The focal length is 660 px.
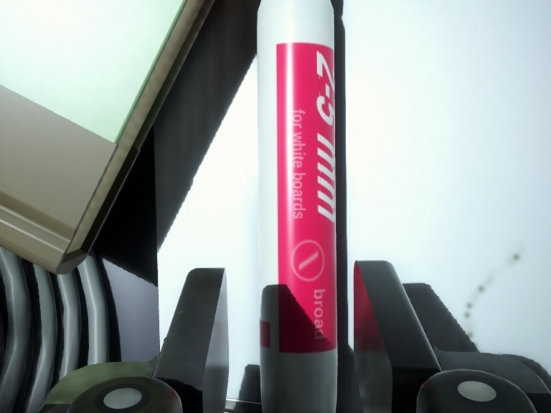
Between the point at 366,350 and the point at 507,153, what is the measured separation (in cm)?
6.8

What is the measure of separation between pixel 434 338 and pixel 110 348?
90 millimetres

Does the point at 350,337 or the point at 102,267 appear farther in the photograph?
the point at 102,267

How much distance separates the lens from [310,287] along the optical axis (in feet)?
0.45

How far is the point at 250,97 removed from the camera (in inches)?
6.18

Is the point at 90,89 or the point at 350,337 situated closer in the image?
the point at 90,89

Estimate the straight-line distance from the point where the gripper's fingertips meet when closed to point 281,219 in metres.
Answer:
0.03

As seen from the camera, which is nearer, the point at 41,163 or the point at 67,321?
the point at 41,163

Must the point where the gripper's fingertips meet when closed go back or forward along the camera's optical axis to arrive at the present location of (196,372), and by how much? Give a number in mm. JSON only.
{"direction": "back", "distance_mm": 38}

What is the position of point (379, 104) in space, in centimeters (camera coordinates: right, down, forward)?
(2.4, -2.4, 15.1)

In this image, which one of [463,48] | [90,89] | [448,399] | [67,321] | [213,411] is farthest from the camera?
[67,321]

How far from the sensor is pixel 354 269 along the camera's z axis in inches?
4.43

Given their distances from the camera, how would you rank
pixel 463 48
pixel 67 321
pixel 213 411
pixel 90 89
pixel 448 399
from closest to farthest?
pixel 448 399 < pixel 213 411 < pixel 90 89 < pixel 463 48 < pixel 67 321

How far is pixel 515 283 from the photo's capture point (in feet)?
0.47

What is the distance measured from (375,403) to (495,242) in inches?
2.65

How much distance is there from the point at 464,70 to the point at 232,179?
2.32 inches

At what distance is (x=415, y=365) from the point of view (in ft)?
0.26

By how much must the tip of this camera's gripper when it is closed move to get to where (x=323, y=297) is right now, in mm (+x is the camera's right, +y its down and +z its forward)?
(7, -1, 22)

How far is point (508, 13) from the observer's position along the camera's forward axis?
146mm

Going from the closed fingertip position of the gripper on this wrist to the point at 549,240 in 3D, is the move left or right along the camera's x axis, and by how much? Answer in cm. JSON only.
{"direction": "right", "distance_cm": 5.7}

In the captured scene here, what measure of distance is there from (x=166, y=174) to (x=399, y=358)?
0.10m

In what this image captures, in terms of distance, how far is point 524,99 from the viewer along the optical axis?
145 millimetres

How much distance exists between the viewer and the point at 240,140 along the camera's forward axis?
157 millimetres

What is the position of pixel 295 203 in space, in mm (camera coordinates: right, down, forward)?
(4, -1, 137)

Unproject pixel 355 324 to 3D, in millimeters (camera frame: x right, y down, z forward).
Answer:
(14, 20, 114)

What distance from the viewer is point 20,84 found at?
127 mm
